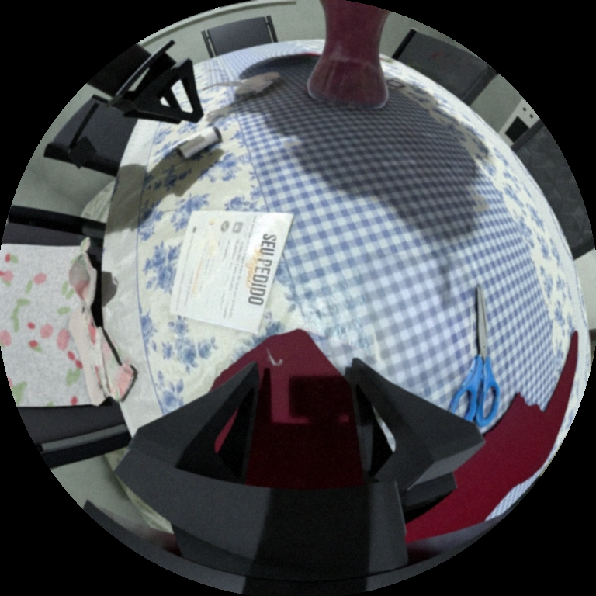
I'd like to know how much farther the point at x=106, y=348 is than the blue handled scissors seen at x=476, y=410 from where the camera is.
2.4 cm
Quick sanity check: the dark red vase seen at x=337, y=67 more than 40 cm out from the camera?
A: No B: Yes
A
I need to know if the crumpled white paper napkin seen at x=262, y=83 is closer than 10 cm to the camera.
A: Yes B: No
B
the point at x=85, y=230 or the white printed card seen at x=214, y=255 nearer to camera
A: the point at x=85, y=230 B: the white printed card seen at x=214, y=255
B
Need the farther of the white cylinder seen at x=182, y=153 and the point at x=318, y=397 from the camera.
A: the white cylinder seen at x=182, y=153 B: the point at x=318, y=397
A
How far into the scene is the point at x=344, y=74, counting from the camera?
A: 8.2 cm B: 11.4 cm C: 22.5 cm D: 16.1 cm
D
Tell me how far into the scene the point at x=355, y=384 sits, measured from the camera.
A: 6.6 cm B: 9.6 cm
B
